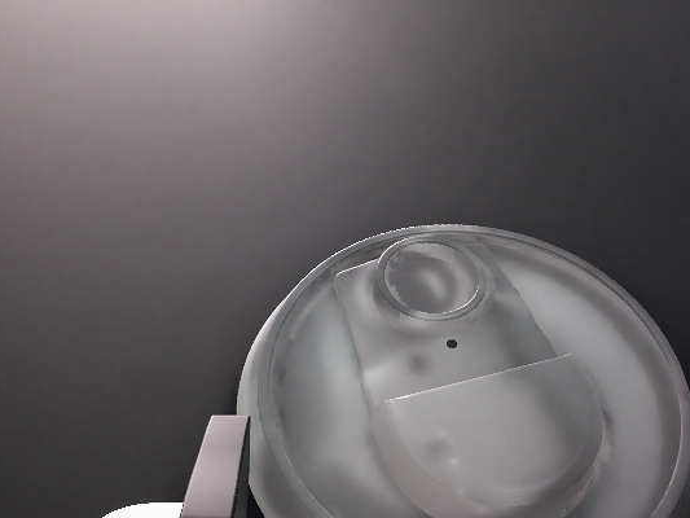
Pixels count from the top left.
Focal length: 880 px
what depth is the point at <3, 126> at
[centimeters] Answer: Maybe 27.4 centimeters.
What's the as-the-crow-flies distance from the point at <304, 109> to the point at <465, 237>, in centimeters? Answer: Looks like 9.9 centimeters.
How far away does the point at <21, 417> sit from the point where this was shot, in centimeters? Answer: The camera is 18.4 centimeters from the point at <21, 417>.
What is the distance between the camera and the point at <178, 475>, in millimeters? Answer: 172 millimeters, roughly.
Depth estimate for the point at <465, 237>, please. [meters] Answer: The camera is 0.201 meters from the point at <465, 237>.
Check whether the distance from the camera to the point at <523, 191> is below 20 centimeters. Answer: No
